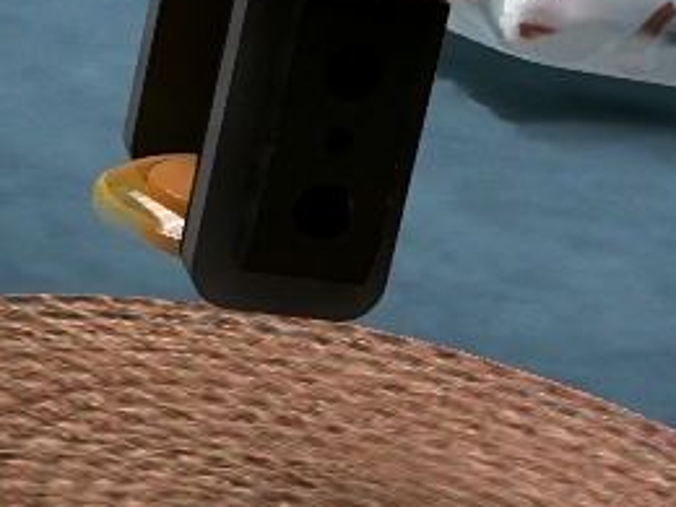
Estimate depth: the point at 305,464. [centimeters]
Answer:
Looking through the camera, the point at 305,464 is about 50.3 centimetres away.
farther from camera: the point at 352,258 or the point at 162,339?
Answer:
As for the point at 352,258 and the point at 162,339, the farther away is the point at 162,339.
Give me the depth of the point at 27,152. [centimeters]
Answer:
From the viewpoint of this photo, the point at 27,152 is 61.7 centimetres away.
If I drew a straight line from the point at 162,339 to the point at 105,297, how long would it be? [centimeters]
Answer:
The distance from the point at 162,339 to the point at 105,297 is 1.4 centimetres.
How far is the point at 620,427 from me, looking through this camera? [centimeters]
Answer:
By my estimate, the point at 620,427 is 53.7 centimetres from the camera.
